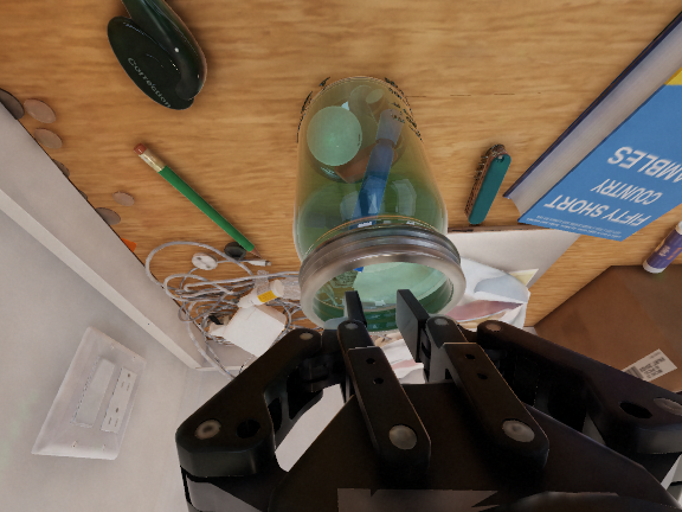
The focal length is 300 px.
**Tell me: the green jar @ 356,173 or the glue stick @ 681,234, which is nearer the camera?**
Going with the green jar.

**Tell me how far into the scene the point at 405,113 sits, measured from the camera.**
That's 20.4 centimetres.

**I'd like the distance from the camera to the point at 342,341.**
Around 11.0 centimetres.

**Kindly provide the distance between the dark green tape dispenser @ 182,72 and the green jar @ 356,173.**
Just about 14.9 centimetres.

